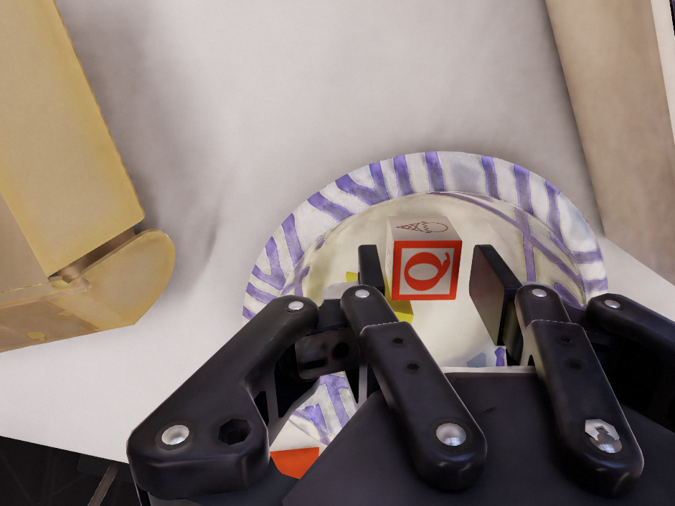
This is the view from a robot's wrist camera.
Please report the distance between the lens and the alphabet block at column 431, row 240. Tell me briefly.
16.9 cm from the camera.
Please report the distance between the lens and pixel column 70, row 170. Tell me briefly.
14.7 cm from the camera.
Please report the distance between the lens and pixel column 67, row 49. Tell me briefly.
13.6 cm from the camera.
